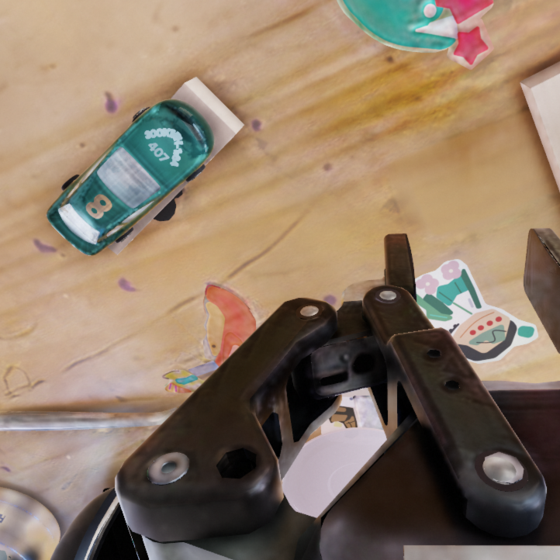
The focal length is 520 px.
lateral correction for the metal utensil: left
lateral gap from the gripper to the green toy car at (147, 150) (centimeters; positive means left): +10.7
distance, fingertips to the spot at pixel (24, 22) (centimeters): 17.9
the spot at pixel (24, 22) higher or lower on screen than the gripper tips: higher
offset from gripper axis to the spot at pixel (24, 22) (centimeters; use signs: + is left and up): (+15.6, +6.7)
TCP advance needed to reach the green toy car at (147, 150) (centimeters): 2.6
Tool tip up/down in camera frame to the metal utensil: down
